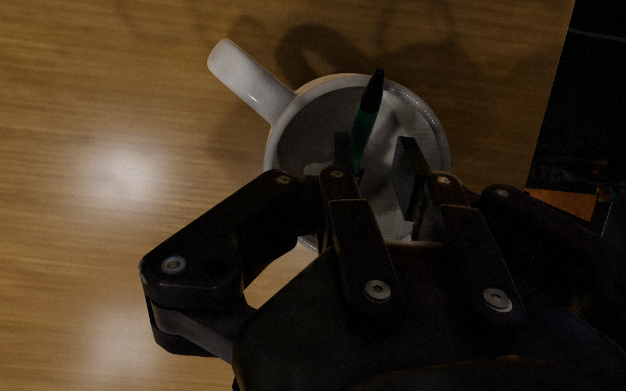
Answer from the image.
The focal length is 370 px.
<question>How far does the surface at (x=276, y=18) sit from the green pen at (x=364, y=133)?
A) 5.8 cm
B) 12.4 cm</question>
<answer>B</answer>
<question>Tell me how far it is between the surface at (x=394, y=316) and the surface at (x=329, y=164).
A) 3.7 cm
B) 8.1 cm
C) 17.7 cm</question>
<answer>B</answer>
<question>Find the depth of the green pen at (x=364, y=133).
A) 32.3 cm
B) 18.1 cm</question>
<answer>B</answer>
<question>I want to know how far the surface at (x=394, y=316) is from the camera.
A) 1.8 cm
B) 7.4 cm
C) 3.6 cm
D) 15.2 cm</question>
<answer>B</answer>
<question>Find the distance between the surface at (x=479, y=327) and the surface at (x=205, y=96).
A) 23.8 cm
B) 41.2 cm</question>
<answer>A</answer>
